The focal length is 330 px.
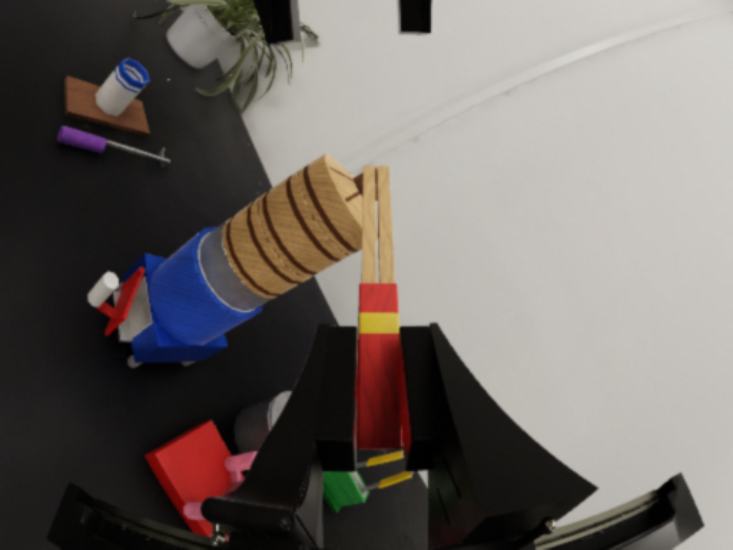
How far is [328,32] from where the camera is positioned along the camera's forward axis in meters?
0.693

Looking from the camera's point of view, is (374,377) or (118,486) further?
(118,486)

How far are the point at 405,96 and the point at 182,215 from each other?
1.746ft

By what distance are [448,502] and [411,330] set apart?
5.7cm

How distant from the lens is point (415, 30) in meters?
0.122

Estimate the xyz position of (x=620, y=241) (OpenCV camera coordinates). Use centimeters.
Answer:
(55.4, -7.3, 56.8)

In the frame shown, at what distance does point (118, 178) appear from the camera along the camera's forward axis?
12.44 inches

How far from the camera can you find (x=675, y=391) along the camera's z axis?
21.15 inches

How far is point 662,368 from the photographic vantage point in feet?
1.801

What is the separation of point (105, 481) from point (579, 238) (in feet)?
2.686

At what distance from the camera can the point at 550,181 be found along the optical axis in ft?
1.973

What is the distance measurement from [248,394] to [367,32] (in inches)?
32.43

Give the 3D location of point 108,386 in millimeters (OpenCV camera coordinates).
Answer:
(-225, 97, 214)

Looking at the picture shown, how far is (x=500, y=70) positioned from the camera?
0.603 metres

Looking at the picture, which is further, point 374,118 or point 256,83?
point 256,83

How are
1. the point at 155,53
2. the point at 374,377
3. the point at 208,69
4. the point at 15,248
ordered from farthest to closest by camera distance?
1. the point at 208,69
2. the point at 155,53
3. the point at 15,248
4. the point at 374,377

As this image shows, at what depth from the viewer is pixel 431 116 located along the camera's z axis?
0.639m

